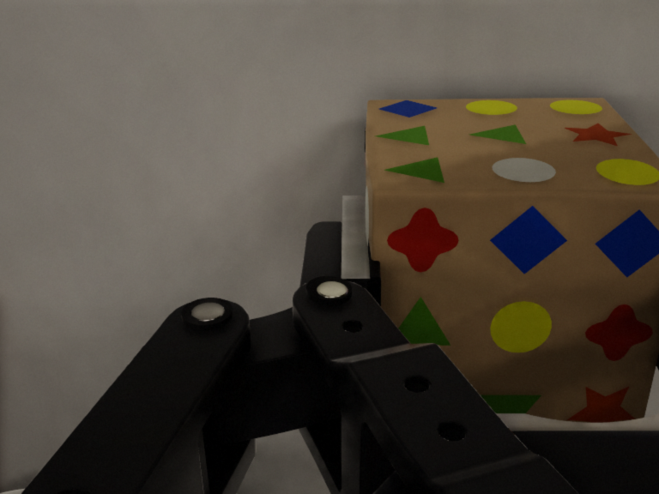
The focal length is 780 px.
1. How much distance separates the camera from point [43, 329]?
22.1 cm
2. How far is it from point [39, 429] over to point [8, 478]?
2.4 cm
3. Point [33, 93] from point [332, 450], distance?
12.2 cm
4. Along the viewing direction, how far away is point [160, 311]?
21.7 cm
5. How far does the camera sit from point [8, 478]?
24.7 cm
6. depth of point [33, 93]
18.9 cm
